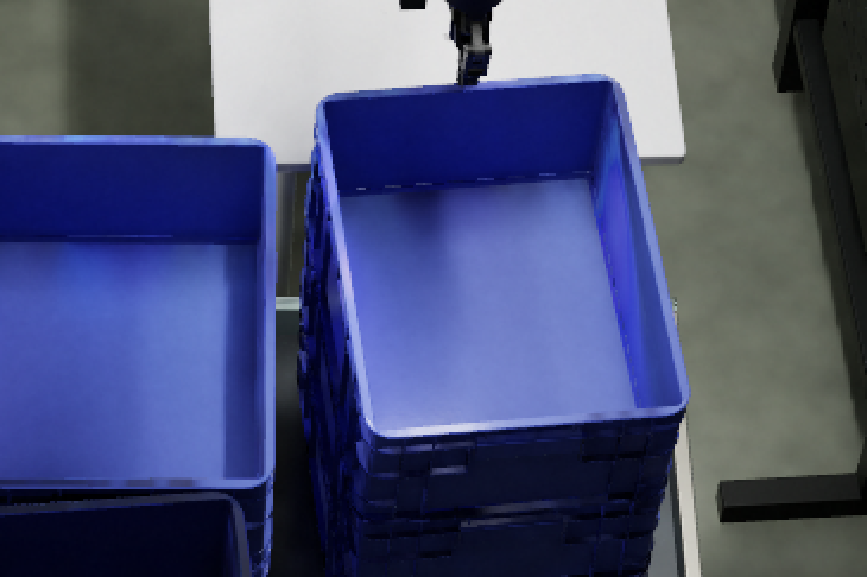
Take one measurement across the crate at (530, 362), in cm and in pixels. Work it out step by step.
Physical span ≈ 35.2 cm
Opposite edges: (323, 321), (662, 268)
Span in the image = √((662 - 323)² + (321 - 268)²) = 343 px
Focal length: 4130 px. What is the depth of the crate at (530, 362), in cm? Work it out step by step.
Depth = focal length × physical span / span in the image = 4130 × 35.2 / 343 = 423.8 cm
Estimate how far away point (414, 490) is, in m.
4.044
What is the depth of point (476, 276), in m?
4.248
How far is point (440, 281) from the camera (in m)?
4.243
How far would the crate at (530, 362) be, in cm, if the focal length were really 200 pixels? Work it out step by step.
Depth = focal length × physical span / span in the image = 200 × 35.2 / 343 = 20.5 cm
